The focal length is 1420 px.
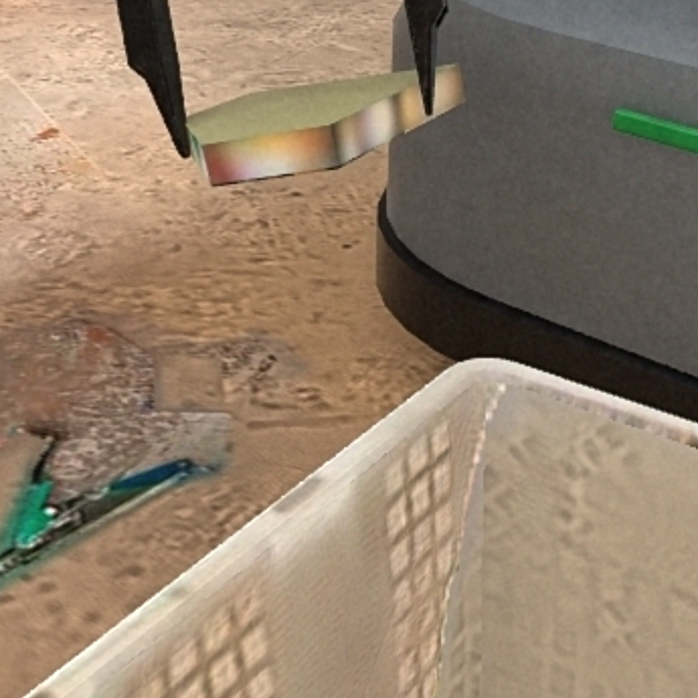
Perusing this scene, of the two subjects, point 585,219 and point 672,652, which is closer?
point 672,652

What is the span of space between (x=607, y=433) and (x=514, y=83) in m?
0.25

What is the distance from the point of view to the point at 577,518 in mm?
514

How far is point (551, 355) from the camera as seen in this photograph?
2.395ft

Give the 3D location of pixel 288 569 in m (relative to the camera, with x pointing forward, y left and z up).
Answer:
(0.439, 0.019, -0.068)

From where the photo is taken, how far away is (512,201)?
714 mm

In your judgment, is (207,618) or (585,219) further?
(585,219)

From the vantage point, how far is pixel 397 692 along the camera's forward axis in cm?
51.9

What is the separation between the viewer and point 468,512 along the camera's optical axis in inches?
20.93

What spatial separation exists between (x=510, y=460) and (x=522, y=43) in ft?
0.83

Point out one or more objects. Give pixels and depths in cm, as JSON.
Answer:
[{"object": "pale green slab", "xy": [361, 122], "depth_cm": 44.5}]

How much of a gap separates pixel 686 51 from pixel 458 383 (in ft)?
0.76

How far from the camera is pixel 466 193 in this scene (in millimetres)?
735

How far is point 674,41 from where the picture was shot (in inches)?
25.43

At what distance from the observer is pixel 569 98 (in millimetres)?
672

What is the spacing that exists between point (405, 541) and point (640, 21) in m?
0.30

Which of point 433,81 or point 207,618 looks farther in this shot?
point 433,81

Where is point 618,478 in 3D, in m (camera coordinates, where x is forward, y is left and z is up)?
(0.497, -0.094, -0.045)
